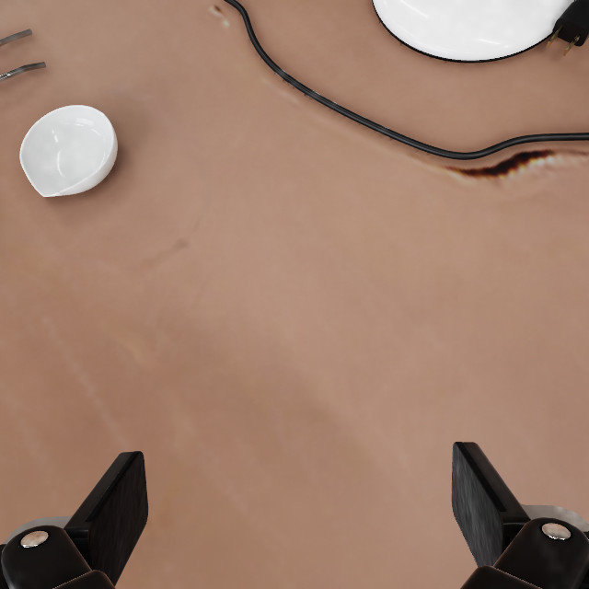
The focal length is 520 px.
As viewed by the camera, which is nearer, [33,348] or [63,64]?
[33,348]

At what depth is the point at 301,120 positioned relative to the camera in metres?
0.369

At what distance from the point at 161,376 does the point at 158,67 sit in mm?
240

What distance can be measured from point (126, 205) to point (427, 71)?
0.232 metres

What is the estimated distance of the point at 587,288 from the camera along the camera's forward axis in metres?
0.307

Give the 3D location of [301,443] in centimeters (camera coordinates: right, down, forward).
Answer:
(0.4, 8.5, 29.8)

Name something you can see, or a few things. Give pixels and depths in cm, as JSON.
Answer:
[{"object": "black power plug", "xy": [573, 27], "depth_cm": 34.9}, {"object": "black cord", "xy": [560, 137], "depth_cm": 33.5}, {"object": "small white bowl", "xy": [78, 145], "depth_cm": 38.0}]

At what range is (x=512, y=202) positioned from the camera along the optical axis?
0.330 meters

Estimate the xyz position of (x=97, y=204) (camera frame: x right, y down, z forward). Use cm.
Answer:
(-13.9, -6.3, 36.7)

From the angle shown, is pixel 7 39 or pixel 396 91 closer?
pixel 396 91

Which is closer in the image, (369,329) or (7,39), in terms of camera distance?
(369,329)

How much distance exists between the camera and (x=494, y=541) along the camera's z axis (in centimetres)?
11.2

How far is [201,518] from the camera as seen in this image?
29.1 cm

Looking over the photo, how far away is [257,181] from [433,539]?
0.243 meters

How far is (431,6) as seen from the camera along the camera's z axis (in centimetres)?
36.5

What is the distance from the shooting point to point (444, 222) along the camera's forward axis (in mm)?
331

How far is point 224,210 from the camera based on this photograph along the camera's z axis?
1.158 ft

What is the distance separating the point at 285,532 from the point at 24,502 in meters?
0.155
